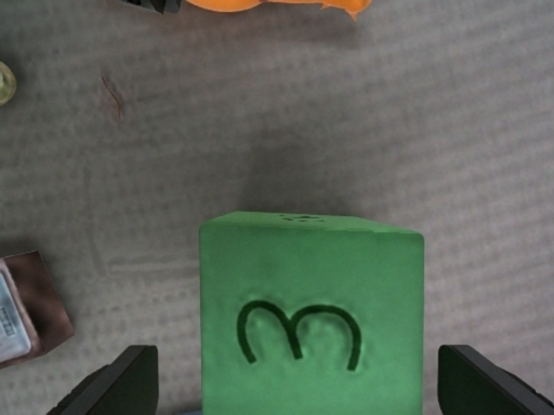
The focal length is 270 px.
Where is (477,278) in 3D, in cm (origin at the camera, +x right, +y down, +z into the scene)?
(11.5, 4.1, 15.5)

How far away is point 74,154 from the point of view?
15.2 centimetres

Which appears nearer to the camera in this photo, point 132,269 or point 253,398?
point 253,398

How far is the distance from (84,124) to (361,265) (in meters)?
0.163

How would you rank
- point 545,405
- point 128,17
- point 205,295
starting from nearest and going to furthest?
point 545,405, point 205,295, point 128,17

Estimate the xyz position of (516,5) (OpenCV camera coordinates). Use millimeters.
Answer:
(133, -112, 150)

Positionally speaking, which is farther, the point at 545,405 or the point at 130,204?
the point at 130,204

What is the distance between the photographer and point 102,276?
0.154 metres

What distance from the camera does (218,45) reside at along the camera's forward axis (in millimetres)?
150

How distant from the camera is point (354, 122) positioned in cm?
15.2

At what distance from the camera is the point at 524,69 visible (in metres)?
0.151

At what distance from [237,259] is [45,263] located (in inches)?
5.50

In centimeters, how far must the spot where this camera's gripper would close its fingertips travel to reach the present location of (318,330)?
1.5

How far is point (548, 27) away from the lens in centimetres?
15.0

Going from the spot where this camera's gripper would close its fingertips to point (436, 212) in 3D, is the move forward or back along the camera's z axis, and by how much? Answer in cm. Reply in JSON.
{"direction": "forward", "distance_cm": 6.5}

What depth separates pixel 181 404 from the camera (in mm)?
157

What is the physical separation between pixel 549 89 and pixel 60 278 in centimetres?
29.6

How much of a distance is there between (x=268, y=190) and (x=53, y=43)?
0.474 feet

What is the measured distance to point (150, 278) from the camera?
15.4cm

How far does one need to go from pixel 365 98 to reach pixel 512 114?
0.083 m

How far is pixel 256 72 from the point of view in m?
0.150

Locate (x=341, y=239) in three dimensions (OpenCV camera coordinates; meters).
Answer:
(0.020, 0.010, 0.083)

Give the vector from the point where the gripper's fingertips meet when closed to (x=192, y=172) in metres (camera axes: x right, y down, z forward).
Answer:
(-0.054, -0.071, 0.064)

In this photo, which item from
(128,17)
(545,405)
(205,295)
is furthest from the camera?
(128,17)

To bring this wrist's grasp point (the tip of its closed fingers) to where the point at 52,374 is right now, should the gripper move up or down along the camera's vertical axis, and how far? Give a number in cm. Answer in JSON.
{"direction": "down", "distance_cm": 4.6}

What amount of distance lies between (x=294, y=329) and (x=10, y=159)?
0.182 metres
